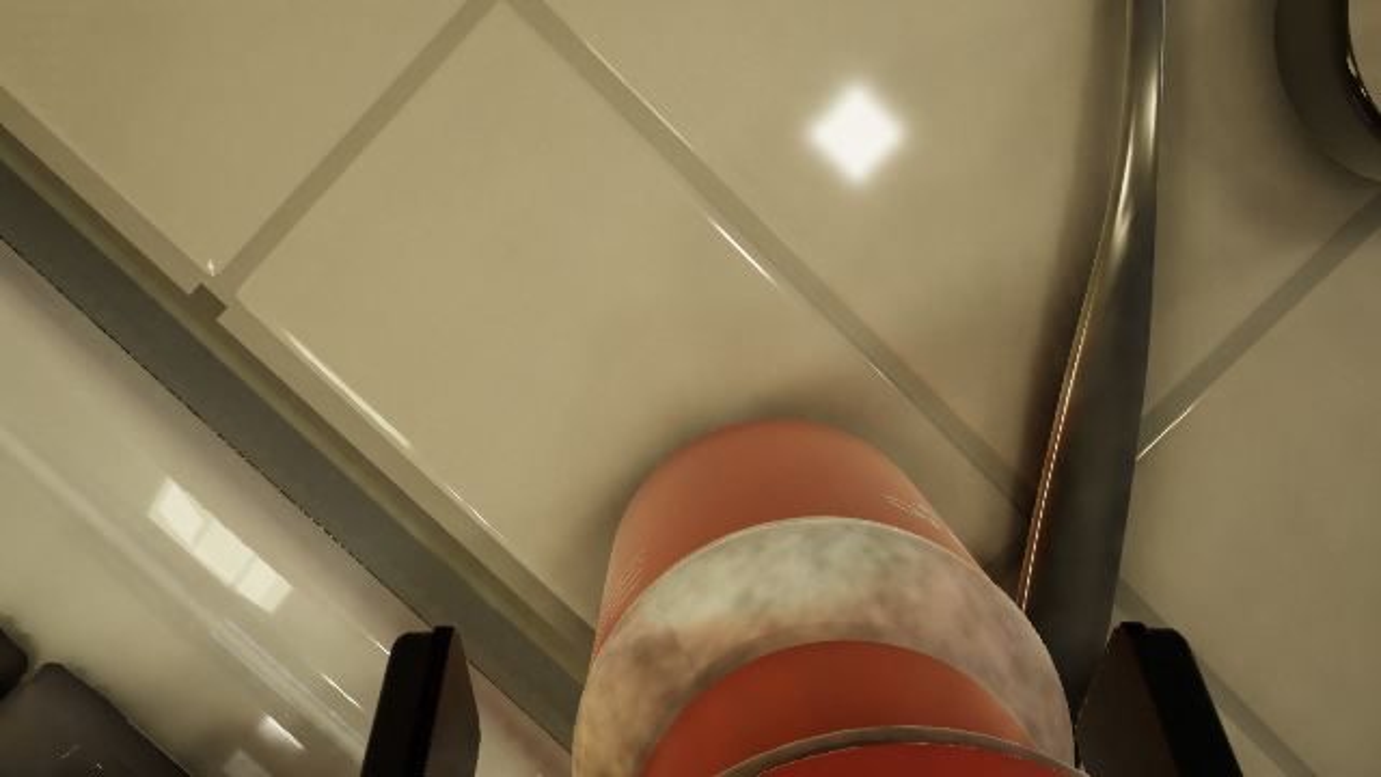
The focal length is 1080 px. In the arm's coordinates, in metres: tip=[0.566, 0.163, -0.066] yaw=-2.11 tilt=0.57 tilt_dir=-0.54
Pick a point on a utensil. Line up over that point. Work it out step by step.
Utensil: at (1064, 525)
Spot straight below the gripper: (758, 544)
Error right in the picture ≈ 0.041 m
Error up in the picture ≈ 0.005 m
Picture right, in the arm's axes = (cos(yaw), sin(yaw)) = (cos(-2.11), sin(-2.11)) = (-0.513, -0.858)
Picture up, in the arm's axes = (-sin(yaw), cos(yaw)) = (0.858, -0.513)
Move = error right * picture right + error up * picture up = 0.041 * (-0.513, -0.858) + 0.005 * (0.858, -0.513) = (-0.017, -0.038) m
Goal = tip + move = (0.566, 0.163) + (-0.017, -0.038) = (0.549, 0.125) m
Distance to move = sqrt((-0.017)^2 + (-0.038)^2) = 0.042 m
Lined up to begin with (within 0.02 m)? 0.042 >= 0.02, so no
